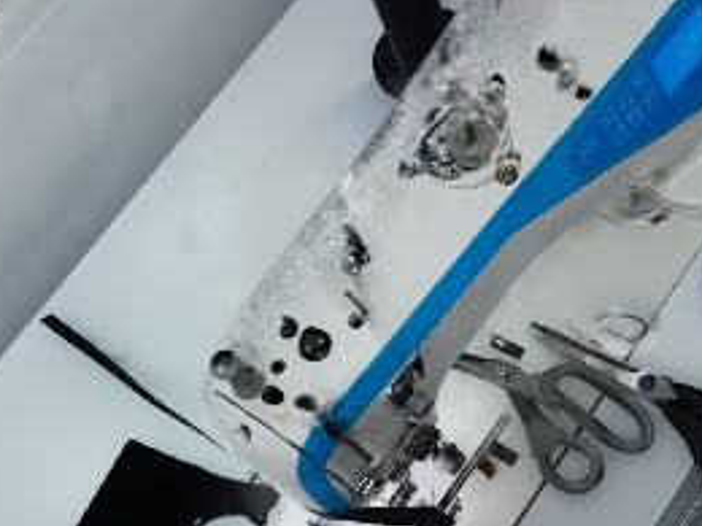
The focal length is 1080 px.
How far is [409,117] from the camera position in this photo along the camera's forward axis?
23.88 inches

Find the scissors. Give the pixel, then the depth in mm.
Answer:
(695,435), 687 mm

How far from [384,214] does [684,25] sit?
20.3cm

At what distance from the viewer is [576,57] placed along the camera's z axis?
58.8 cm

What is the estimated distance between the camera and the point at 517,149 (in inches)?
22.66

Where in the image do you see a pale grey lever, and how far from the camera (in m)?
(676,190), 0.674 m

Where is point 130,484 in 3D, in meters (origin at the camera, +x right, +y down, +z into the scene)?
(-0.158, 0.161, 0.798)

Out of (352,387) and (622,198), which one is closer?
(352,387)

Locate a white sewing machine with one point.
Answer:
[554, 95]

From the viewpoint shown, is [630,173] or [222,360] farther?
[630,173]

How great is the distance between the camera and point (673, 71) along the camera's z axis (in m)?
0.604

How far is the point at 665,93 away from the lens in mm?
605

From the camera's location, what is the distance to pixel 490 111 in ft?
1.929

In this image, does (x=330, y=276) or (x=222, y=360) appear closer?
(x=222, y=360)

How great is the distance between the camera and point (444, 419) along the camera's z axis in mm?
756

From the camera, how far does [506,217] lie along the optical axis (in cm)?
57.0

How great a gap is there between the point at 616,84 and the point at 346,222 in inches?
6.55

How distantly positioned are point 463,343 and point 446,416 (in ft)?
0.532

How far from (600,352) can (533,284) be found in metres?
0.073

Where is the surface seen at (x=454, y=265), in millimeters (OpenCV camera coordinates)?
(55, 1, 562)
